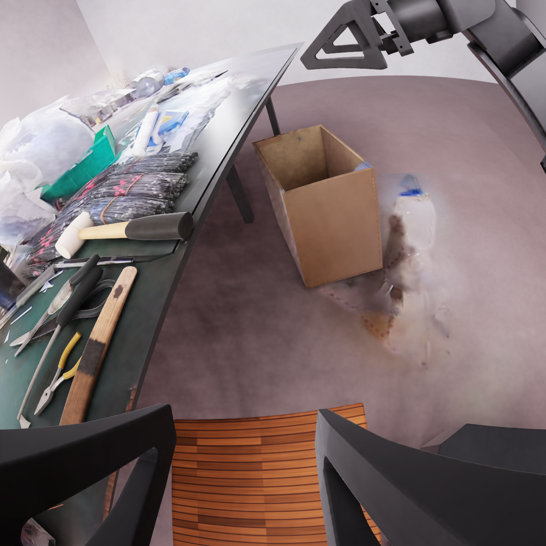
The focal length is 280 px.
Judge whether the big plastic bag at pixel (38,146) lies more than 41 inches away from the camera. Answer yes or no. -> No.
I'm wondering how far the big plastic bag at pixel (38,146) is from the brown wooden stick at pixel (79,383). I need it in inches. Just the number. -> 23.5
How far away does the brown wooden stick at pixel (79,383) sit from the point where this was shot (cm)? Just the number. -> 23.2
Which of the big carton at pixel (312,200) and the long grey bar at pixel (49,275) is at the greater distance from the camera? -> big carton
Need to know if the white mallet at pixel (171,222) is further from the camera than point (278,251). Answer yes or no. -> No.
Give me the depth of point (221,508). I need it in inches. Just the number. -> 14.4
